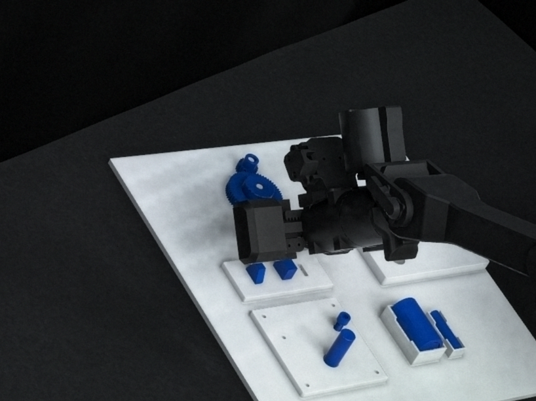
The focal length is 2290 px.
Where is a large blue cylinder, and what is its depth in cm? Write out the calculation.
Position in the image: (423, 333)
Edge pixels: (399, 300), (432, 349)
Size in the image = √((432 − 399)² + (349 − 300)²) = 59 px
Real size ≈ 6.2 cm
Depth = focal length × real size / size in the image = 2290 × 6.2 / 59 = 240.6 cm
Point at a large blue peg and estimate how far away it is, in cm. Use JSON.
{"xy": [331, 360], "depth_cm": 228.3}
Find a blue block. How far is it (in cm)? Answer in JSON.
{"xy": [290, 267], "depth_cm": 234.0}
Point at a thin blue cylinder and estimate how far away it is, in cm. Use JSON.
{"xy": [455, 343], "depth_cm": 238.0}
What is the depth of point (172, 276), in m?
2.306
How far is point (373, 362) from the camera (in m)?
2.317
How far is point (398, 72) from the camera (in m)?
2.712
